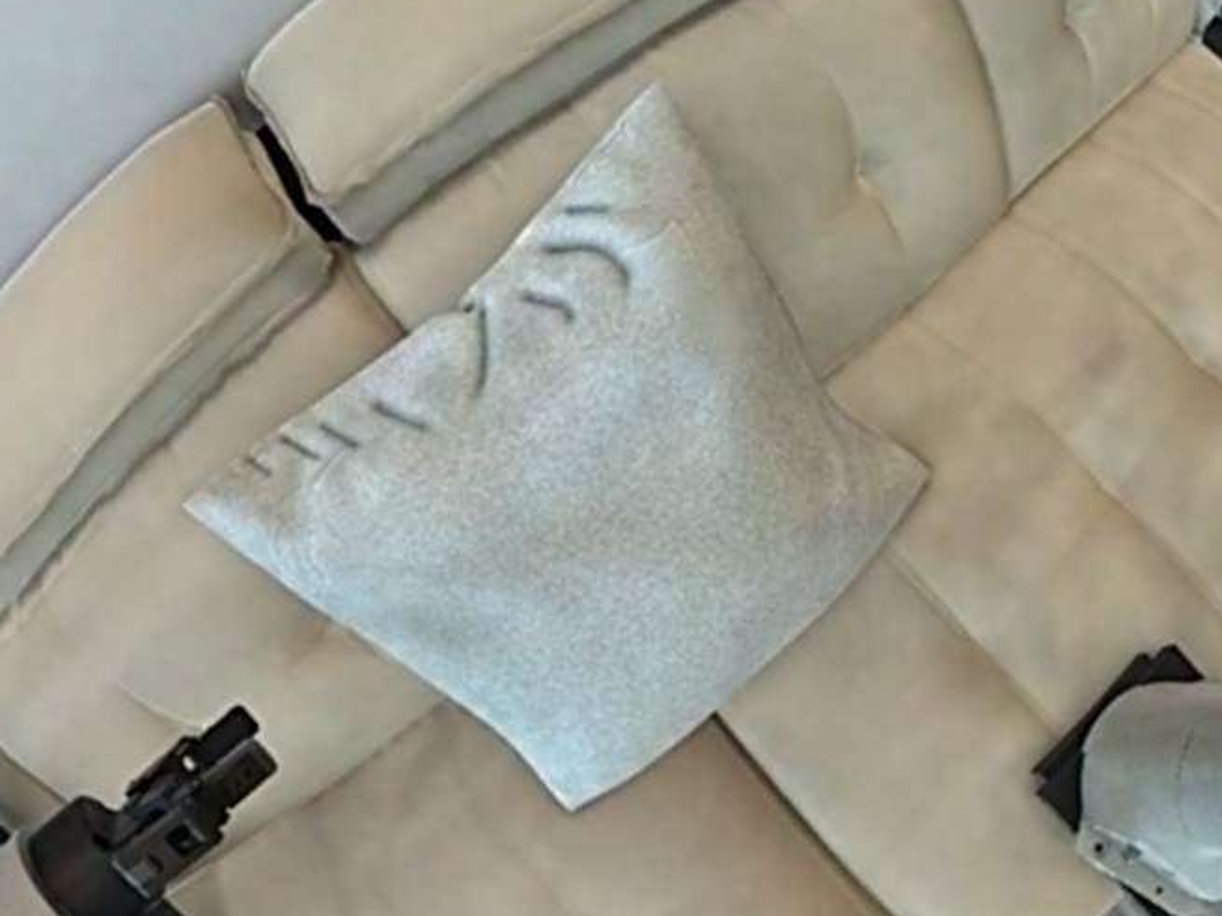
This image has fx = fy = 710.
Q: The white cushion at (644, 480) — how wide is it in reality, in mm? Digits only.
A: 351
